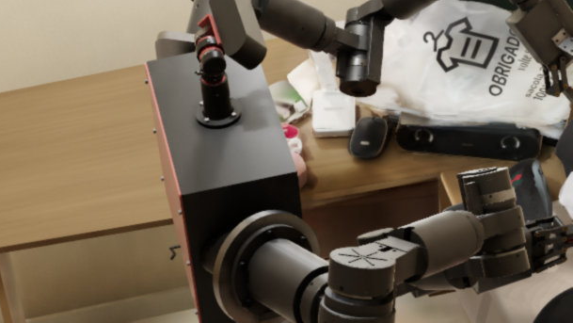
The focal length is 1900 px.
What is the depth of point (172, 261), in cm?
418.8
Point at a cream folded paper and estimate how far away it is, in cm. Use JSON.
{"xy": [308, 74], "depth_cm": 360.1}
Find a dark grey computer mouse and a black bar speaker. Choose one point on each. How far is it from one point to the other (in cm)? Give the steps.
Dark grey computer mouse: at (361, 136), depth: about 344.4 cm
Black bar speaker: at (529, 141), depth: about 335.6 cm
Difference across the image: about 28.9 cm
Depth difference = 344.4 - 335.6 = 8.8 cm
Distance = sqrt(difference across the image^2 + depth difference^2) = sqrt(28.9^2 + 8.8^2) = 30.2 cm
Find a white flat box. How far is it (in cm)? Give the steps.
Location: (331, 104)
Opposite edges: (312, 113), (354, 113)
Size in the image = 354 - 312 = 42 px
Real size: about 7.8 cm
Distance from the camera = focal length * real size / size in the image = 1900 * 7.8 / 42 = 352.9 cm
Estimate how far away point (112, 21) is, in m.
3.766
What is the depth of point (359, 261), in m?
2.405
